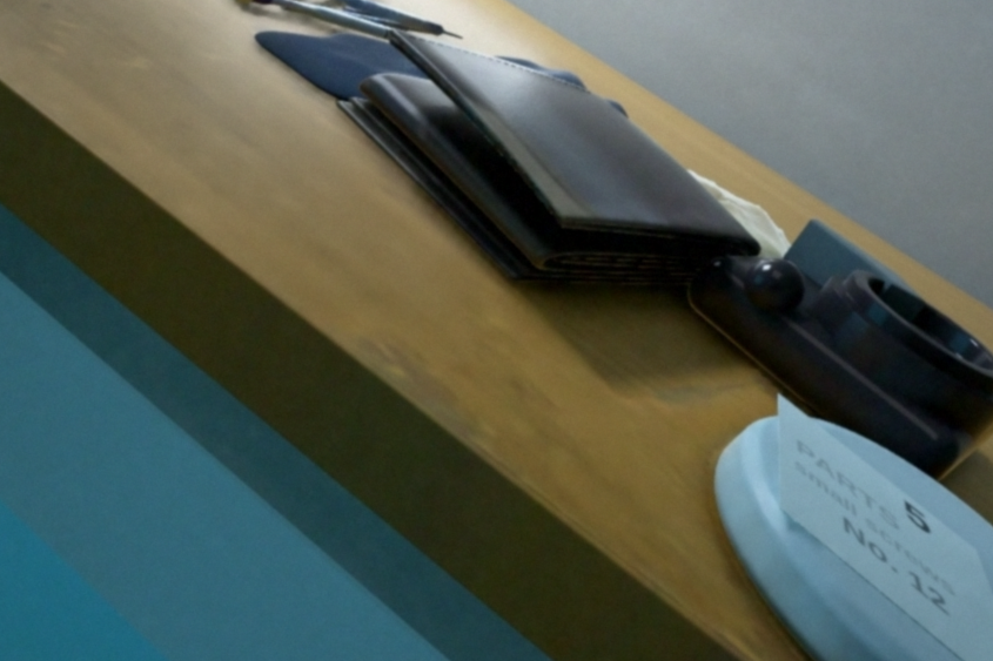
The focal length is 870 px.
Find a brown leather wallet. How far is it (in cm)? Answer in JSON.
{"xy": [495, 116], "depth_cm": 22.3}
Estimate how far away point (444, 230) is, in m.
0.229
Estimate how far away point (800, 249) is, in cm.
29.6
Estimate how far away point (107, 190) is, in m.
0.174
